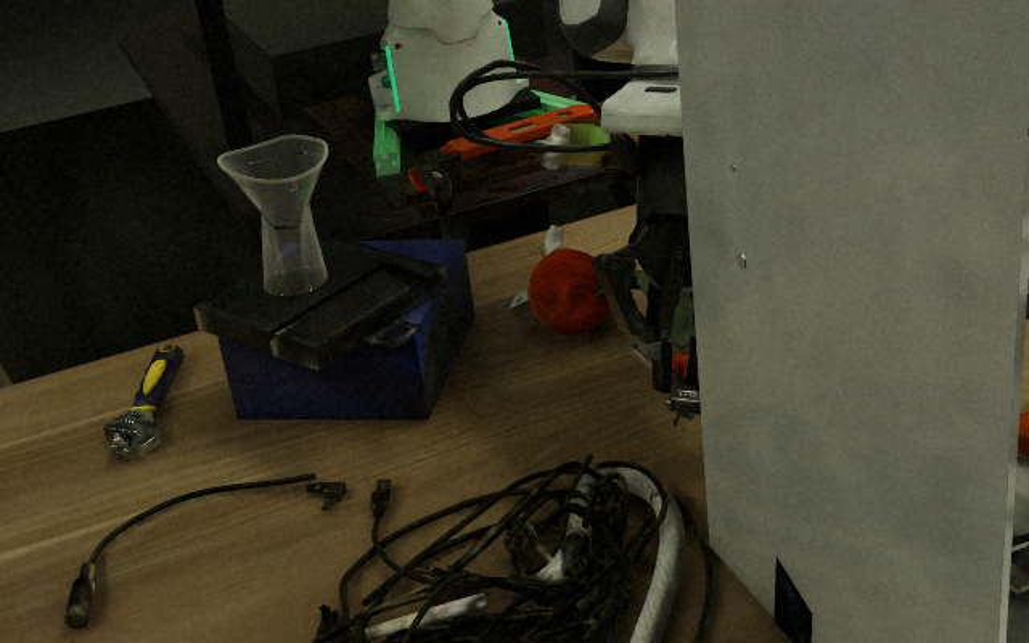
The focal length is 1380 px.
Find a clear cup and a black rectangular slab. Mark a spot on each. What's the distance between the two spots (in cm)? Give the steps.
Clear cup: at (274, 174), depth ≈ 115.7 cm
Black rectangular slab: at (365, 283), depth ≈ 114.0 cm
Gap across the image ≈ 12.2 cm
Depth gap = 115.7 - 114.0 = 1.7 cm
Total distance = √(gap across the image² + depth gap²) = √(12.2² + 1.7²) = 12.3 cm
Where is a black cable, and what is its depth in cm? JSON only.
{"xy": [76, 600], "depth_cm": 94.9}
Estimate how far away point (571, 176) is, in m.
1.49
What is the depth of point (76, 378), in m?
1.27
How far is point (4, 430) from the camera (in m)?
1.21
